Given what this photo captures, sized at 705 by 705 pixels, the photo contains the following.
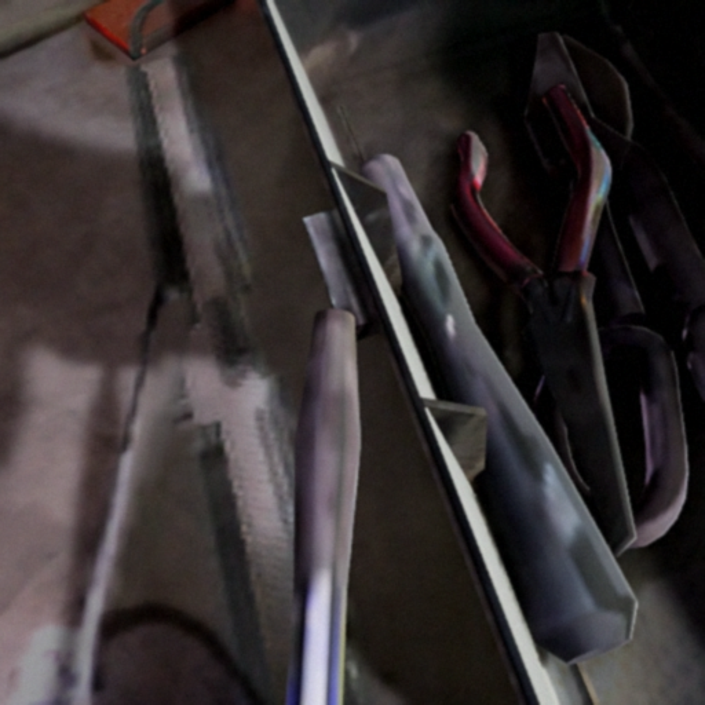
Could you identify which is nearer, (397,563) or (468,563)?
(468,563)

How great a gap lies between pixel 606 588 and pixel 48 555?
196 millimetres

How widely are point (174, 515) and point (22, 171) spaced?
20.6 cm

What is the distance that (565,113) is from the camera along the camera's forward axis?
0.955 feet

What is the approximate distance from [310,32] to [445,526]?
23.0 cm

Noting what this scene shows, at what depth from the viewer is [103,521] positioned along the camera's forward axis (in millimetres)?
273

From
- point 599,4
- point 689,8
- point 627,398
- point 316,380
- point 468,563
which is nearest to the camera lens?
point 316,380

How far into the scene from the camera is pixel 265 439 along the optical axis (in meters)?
0.281

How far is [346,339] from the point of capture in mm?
98

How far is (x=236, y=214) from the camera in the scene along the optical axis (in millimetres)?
337

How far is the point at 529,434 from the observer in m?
0.231

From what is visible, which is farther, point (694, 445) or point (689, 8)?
point (689, 8)

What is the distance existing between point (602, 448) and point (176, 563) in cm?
15.4

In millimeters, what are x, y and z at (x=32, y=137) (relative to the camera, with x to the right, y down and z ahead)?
(-167, -112, 378)

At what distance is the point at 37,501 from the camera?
0.919 ft

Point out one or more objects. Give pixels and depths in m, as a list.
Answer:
- screwdriver [311, 668]: 0.082 m
- red handled pliers [572, 375]: 0.244 m

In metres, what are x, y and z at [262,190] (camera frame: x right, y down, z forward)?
(-0.043, -0.076, 0.341)

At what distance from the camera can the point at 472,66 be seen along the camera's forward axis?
357 mm
